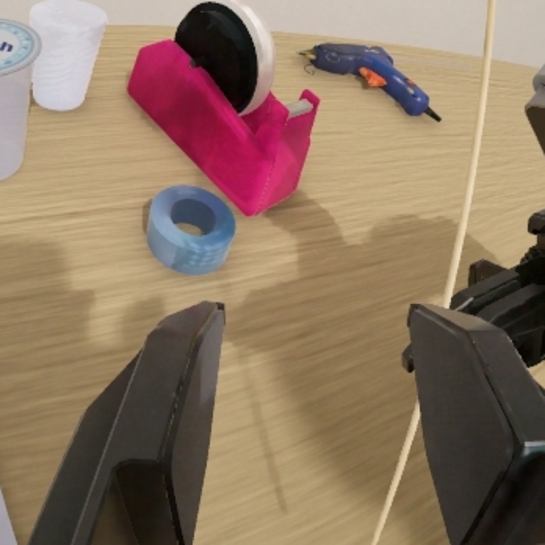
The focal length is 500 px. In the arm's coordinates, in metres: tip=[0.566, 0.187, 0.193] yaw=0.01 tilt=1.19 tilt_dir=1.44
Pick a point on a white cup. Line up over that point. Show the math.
White cup: pixel (63, 28)
Where the gripper would land: (183, 480)
Gap right in the image: about -0.148 m
Gap up in the image: about 0.247 m
Image right, in the arm's axes = (cos(yaw), sin(yaw)) = (cos(0.01), sin(0.01)) = (1.000, 0.010)
Image up, in the arm's axes = (-sin(yaw), cos(yaw)) = (-0.010, 1.000)
Move = gap right * image right + gap up * image up = -0.148 * (1.000, 0.010) + 0.247 * (-0.010, 1.000) = (-0.150, 0.246) m
Goal = tip + move = (0.566, 0.187) + (-0.150, 0.246) = (0.416, 0.433) m
Length of the move = sqrt((-0.150)^2 + 0.246^2) = 0.288 m
Lined up before the move (within 0.02 m)? 0.288 >= 0.02, so no
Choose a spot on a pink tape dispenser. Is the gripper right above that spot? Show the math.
Pink tape dispenser: pixel (174, 97)
Where the gripper would land: (183, 480)
Gap right in the image: about -0.057 m
Gap up in the image: about 0.267 m
Image right, in the arm's axes = (cos(yaw), sin(yaw)) = (cos(0.01), sin(0.01)) = (1.000, 0.010)
Image up, in the arm's axes = (-sin(yaw), cos(yaw)) = (-0.010, 1.000)
Move = gap right * image right + gap up * image up = -0.057 * (1.000, 0.010) + 0.267 * (-0.010, 1.000) = (-0.060, 0.266) m
Goal = tip + move = (0.566, 0.187) + (-0.060, 0.266) = (0.506, 0.453) m
Length of the move = sqrt((-0.060)^2 + 0.266^2) = 0.273 m
Lined up (within 0.02 m)? 0.273 >= 0.02, so no
